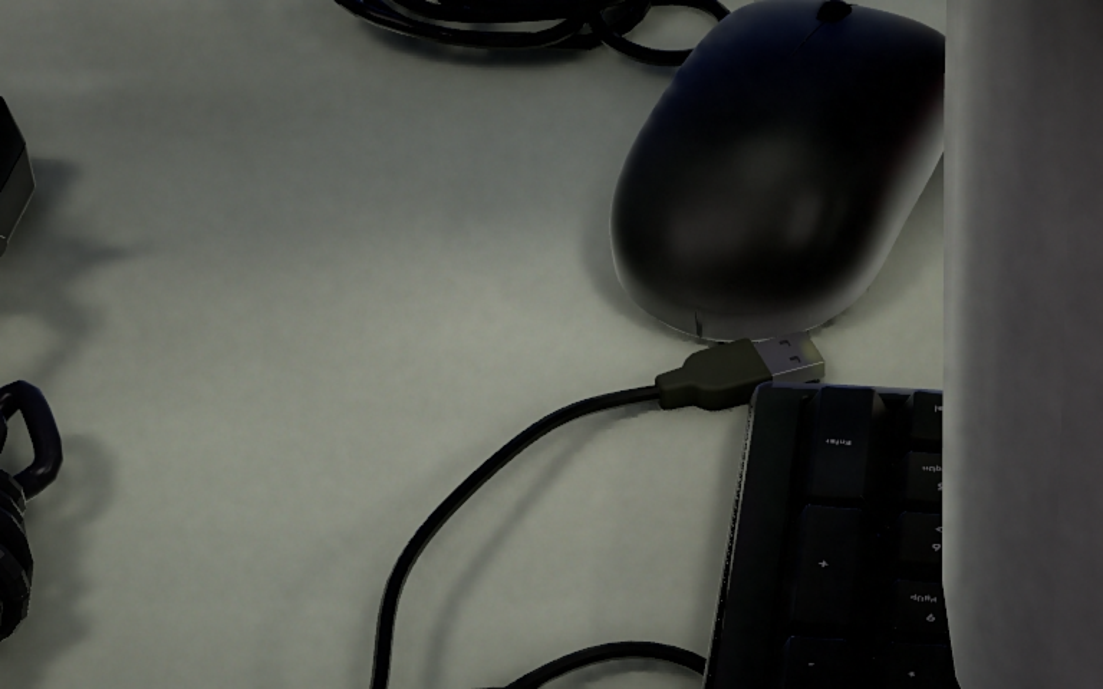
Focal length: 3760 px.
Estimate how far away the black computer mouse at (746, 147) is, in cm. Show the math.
Physical span ≈ 6.2 cm
Edges: (658, 100), (900, 230)
Span in pixels = √((900 − 658)² + (230 − 100)²) = 275 px
Depth = focal length × physical span / span in pixels = 3760 × 6.2 / 275 = 84.8 cm
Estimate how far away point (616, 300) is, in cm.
84.3
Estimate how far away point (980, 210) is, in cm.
33.0
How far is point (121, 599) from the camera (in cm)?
77.6
